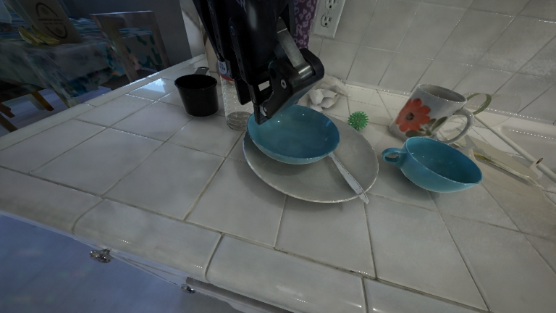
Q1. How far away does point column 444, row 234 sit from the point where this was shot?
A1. 21.7 cm

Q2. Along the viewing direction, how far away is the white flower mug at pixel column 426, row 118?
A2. 32.0 cm

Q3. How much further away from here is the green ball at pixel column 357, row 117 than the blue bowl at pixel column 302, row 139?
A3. 5.3 cm

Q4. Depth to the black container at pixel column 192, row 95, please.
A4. 30.4 cm

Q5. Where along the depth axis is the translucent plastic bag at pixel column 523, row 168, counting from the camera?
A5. 33.8 cm

